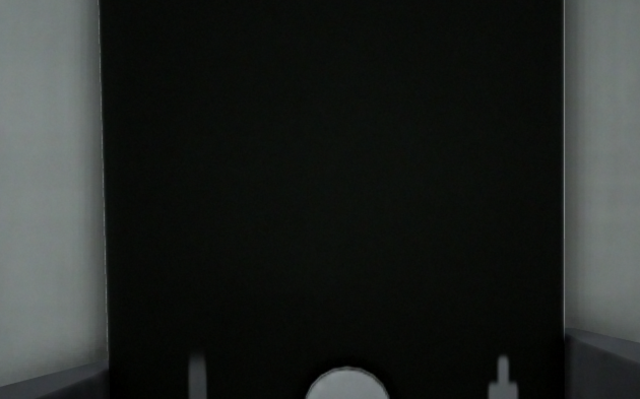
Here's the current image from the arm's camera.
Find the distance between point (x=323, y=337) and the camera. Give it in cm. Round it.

Its depth is about 10 centimetres.

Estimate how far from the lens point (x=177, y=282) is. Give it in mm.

It's about 104 millimetres away.

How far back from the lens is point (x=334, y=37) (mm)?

Depth: 102 millimetres.

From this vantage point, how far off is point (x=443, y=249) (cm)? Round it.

Maybe 10 centimetres.

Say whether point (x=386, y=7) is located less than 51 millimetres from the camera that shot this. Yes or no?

no

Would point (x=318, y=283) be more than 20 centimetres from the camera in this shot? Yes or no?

no

